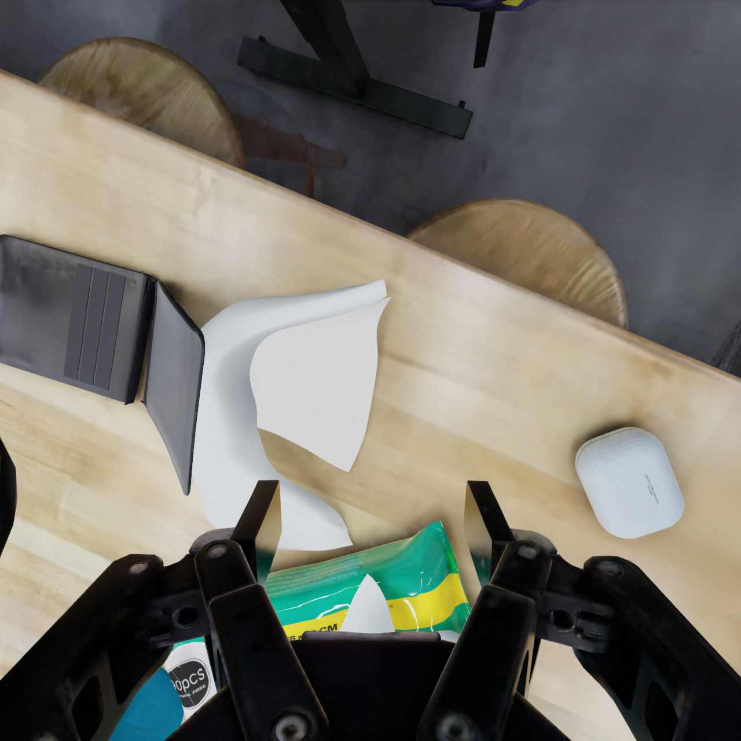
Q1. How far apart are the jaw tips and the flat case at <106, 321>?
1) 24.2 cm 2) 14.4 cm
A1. 1)

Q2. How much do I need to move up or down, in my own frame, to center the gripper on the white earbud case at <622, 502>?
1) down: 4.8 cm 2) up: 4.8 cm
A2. 1)

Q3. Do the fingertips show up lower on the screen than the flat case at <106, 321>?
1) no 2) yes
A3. 2)

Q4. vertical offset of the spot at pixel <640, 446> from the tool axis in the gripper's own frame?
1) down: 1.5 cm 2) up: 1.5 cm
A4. 1)

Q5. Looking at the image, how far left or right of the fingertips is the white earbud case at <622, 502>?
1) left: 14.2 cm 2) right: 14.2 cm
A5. 2)

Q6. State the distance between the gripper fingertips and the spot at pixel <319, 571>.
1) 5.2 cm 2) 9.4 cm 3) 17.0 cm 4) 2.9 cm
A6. 3)

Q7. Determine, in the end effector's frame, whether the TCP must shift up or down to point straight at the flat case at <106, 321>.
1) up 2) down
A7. 1)

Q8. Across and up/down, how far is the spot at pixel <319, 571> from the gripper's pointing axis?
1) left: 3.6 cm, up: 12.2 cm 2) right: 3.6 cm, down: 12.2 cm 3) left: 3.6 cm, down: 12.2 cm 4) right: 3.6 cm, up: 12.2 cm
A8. 3)

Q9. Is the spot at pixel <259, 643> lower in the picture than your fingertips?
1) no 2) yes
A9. 2)

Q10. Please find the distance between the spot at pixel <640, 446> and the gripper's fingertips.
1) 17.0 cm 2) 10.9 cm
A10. 1)

